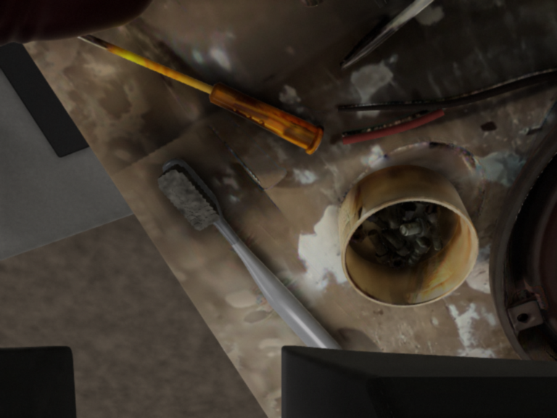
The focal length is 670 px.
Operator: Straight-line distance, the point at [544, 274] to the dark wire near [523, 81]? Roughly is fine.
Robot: around 3 inches
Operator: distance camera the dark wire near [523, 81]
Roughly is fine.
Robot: around 11 inches
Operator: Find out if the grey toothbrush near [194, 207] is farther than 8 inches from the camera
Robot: yes
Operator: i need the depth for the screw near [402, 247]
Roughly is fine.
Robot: around 13 inches
